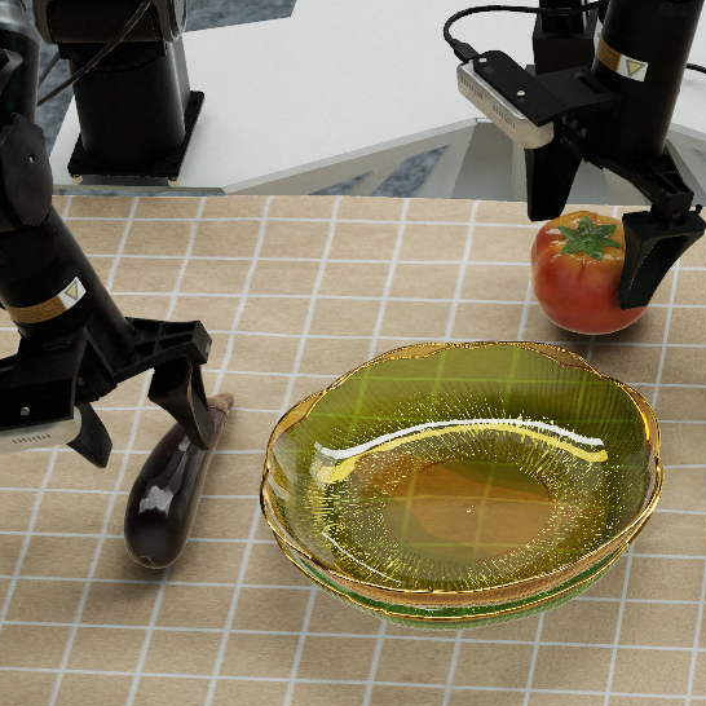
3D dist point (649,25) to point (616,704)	0.4 m
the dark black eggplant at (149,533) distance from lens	2.4 m
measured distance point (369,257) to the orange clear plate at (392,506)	0.3 m
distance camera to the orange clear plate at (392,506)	2.4 m
